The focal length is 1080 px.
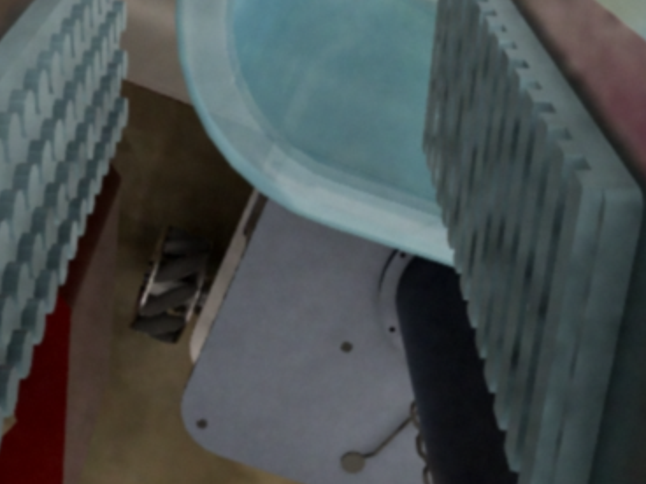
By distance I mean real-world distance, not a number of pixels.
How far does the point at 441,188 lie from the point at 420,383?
0.89 metres

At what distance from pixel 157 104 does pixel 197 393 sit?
0.38 m

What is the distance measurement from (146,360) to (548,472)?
1.48 m

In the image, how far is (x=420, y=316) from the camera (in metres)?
1.04

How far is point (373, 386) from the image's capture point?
121.8cm

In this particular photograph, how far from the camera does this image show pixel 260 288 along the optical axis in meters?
1.16

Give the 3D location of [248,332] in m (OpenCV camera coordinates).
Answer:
(-0.081, 0.098, 1.183)

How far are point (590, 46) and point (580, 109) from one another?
0.43 inches

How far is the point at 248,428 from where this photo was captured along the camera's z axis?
4.053 feet

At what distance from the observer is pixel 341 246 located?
1.14m

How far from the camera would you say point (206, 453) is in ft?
5.19

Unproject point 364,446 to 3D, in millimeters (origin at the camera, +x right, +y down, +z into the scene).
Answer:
(47, 232, 1251)

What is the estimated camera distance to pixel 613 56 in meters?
0.07

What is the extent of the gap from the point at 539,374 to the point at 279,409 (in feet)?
3.87

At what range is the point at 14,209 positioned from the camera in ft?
0.22

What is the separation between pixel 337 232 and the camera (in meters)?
1.14

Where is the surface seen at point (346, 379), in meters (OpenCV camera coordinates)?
(0.026, 0.152, 1.213)
